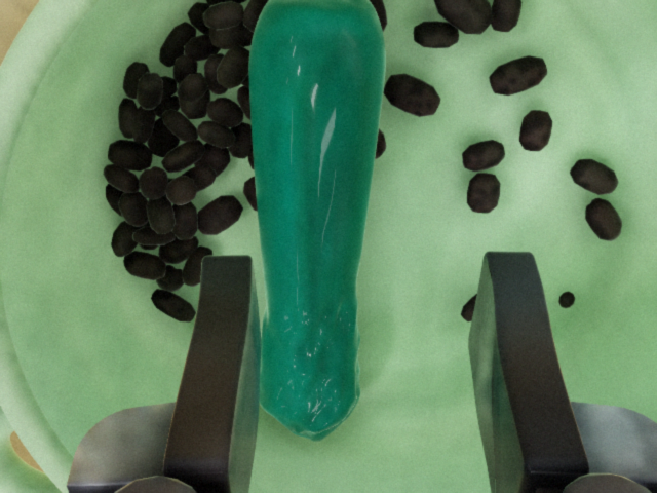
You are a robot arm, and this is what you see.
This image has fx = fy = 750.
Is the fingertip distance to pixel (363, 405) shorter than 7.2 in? Yep.
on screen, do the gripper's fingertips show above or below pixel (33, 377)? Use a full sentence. The gripper's fingertips appear above pixel (33, 377) in the camera image.
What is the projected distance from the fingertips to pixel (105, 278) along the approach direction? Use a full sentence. Along where the gripper points, the separation between its tips and pixel (105, 278) is 1.6 in.
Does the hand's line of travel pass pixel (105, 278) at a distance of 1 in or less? Nope.
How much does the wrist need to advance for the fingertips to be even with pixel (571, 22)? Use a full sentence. The forward offset of pixel (571, 22) from the gripper's fingertips along the approach axis is 2.8 in.
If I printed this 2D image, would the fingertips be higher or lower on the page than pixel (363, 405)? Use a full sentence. In the 2D image, the fingertips appear higher than pixel (363, 405).
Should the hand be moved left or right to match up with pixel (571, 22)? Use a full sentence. The lateral correction needed for pixel (571, 22) is to the right.
